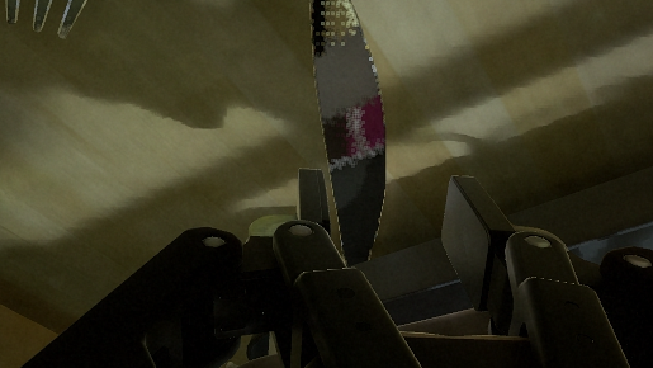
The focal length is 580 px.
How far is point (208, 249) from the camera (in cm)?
11.6
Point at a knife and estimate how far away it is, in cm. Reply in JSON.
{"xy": [336, 28], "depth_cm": 17.2}
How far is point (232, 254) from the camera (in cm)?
11.6
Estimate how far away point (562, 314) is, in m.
0.09
